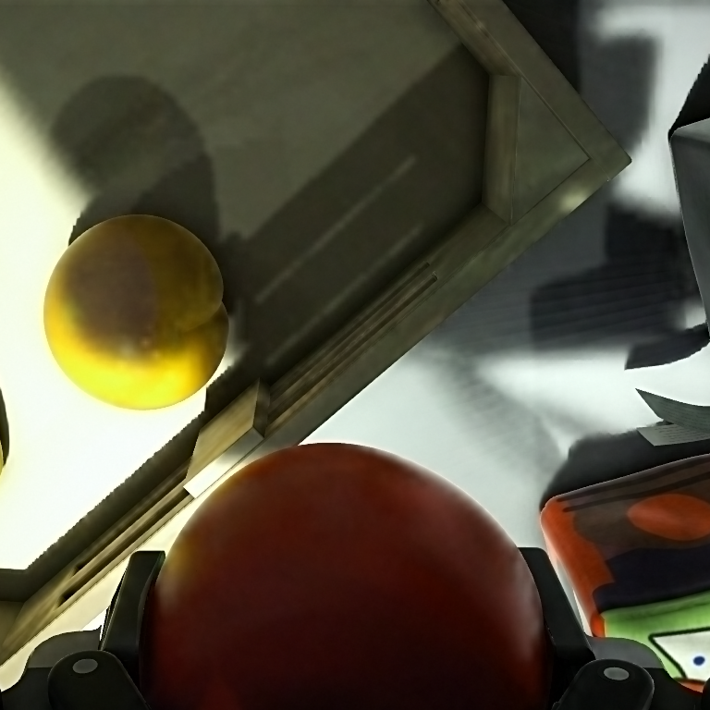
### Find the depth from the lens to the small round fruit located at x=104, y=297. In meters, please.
0.28 meters

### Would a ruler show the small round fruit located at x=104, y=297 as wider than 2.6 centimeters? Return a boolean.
True

